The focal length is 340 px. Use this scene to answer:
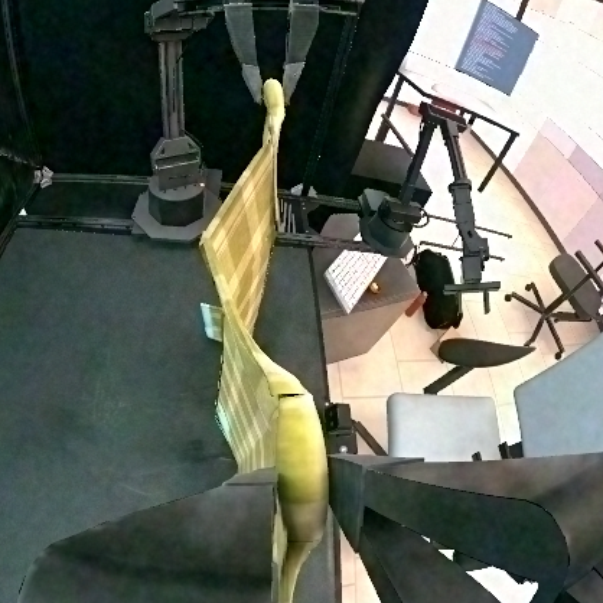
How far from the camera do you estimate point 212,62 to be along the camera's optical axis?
0.617 metres

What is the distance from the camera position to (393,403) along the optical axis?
978 millimetres

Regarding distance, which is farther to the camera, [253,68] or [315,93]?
[315,93]

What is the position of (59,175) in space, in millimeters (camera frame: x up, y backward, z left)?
(345, -704, 657)

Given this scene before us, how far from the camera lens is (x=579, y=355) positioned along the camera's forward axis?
739mm

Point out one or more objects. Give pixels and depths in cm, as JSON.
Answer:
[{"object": "keyboard", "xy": [346, 279], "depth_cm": 107.4}]

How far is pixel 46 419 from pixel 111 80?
0.711 metres

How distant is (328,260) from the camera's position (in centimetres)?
113.9

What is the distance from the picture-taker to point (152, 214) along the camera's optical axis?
2.208ft

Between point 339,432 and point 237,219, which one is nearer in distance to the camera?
point 237,219

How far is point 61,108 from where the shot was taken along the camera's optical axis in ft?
1.815

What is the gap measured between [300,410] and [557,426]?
106.3 centimetres

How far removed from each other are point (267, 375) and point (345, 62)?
0.701 metres

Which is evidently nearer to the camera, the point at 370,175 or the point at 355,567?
the point at 355,567

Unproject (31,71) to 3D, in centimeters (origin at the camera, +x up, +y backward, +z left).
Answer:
(52.6, -45.1, 60.1)

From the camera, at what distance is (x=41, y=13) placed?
348mm

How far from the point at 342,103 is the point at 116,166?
2.039 ft

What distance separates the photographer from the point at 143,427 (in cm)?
47.0
